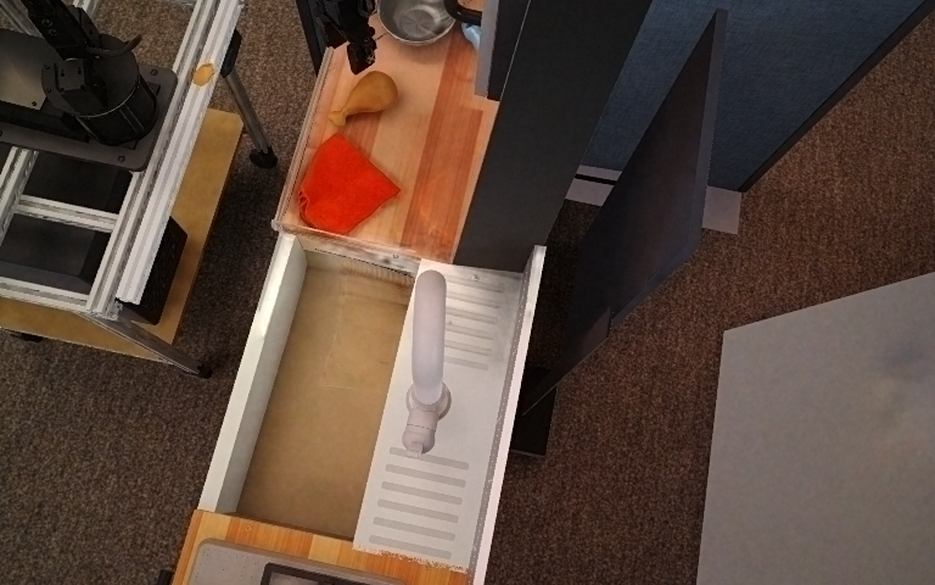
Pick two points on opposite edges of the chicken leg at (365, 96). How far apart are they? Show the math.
Physical span ≈ 8.8 cm
Edge pixels: (327, 115), (394, 82)
Span in the image = √((394 - 327)² + (115 - 82)²) = 75 px
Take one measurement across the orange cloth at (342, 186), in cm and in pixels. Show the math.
Physical span ≈ 10.5 cm
Edge pixels: (307, 225), (368, 159)
Span in the image = √((368 - 307)² + (225 - 159)²) = 90 px
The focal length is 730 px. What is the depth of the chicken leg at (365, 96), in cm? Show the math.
Distance from the camera = focal length · physical span / span in the image = 730 · 8.8 / 75 = 85.7 cm
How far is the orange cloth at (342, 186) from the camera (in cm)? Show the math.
Distance from the camera = focal length · physical span / span in the image = 730 · 10.5 / 90 = 85.2 cm
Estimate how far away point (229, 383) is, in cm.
130.9
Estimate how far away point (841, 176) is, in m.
1.480
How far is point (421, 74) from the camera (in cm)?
89.5
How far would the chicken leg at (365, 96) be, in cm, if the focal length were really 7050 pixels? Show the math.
Distance from the camera = focal length · physical span / span in the image = 7050 · 8.8 / 75 = 827.2 cm
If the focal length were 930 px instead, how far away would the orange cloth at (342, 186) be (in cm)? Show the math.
Distance from the camera = focal length · physical span / span in the image = 930 · 10.5 / 90 = 108.5 cm
